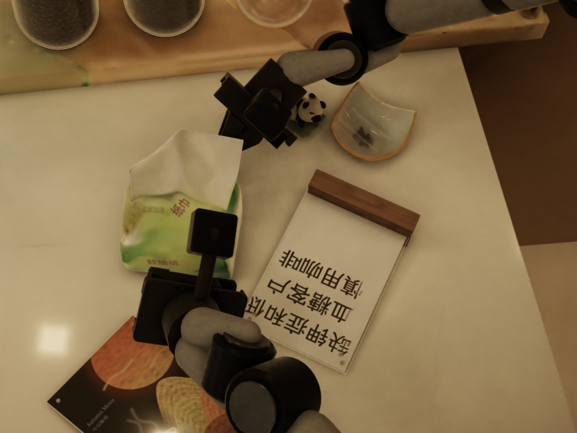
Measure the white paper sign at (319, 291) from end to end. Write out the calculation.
Real size ≈ 19.7 cm
Opposite edges: (292, 349), (367, 191)
Apparent size = √((367 - 292)² + (349 - 191)²) = 175 px
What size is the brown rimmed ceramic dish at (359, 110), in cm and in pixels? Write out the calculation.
Real size ≈ 9.4 cm
Opposite edges: (337, 109), (405, 143)
Apparent size = √((405 - 337)² + (143 - 109)²) = 76 px
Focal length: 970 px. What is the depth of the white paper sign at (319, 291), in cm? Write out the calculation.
Distance = focal length · real size / apparent size = 970 · 19.7 / 175 = 109.2 cm
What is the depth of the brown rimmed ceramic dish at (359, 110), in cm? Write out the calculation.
Distance = focal length · real size / apparent size = 970 · 9.4 / 76 = 120.0 cm
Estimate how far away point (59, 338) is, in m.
1.033
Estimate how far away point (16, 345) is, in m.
1.025
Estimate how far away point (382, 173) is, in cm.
117.3
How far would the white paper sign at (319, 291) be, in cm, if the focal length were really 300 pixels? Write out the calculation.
Distance = focal length · real size / apparent size = 300 · 19.7 / 175 = 33.8 cm
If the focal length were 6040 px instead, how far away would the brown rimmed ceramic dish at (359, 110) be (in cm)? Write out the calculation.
Distance = focal length · real size / apparent size = 6040 · 9.4 / 76 = 747.1 cm
